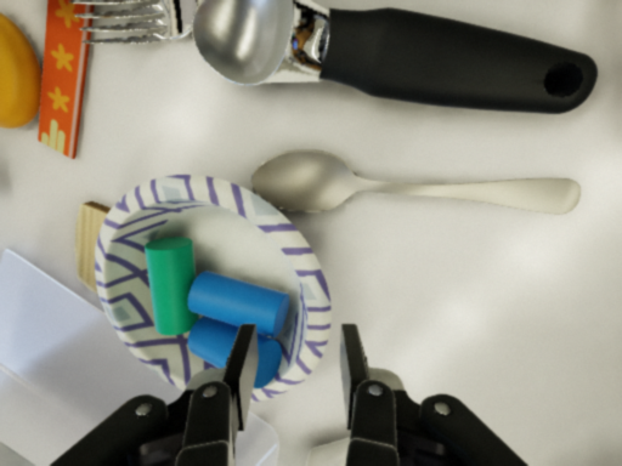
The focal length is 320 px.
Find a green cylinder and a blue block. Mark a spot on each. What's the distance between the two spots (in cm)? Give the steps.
Green cylinder: pixel (169, 261), depth ≈ 19.2 cm
Blue block: pixel (213, 291), depth ≈ 19.7 cm
Offset across the image ≈ 3.1 cm
Depth offset = 19.7 - 19.2 = 0.5 cm
Distance = √(offset across the image² + depth offset²) = √(3.1² + 0.5²) = 3.1 cm
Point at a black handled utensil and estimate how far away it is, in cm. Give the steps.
Position in the image: (373, 54)
Edge pixels: (192, 33), (597, 76)
Size in the image = √((597 - 192)² + (76 - 33)²) = 407 px
Real size ≈ 18.3 cm
Depth = focal length × real size / size in the image = 320 × 18.3 / 407 = 14.4 cm
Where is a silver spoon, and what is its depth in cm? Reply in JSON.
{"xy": [273, 180], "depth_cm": 18.2}
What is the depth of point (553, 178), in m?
0.159
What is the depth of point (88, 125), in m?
0.211
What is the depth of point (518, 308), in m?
0.186
